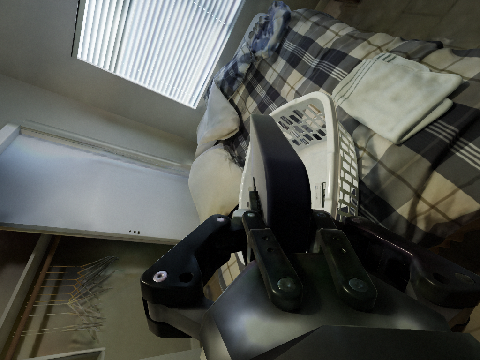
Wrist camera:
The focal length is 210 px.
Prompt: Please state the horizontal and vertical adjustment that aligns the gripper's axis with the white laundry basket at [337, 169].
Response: right: 228 mm, down: 84 mm

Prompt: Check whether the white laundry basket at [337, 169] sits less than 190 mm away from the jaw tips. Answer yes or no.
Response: no

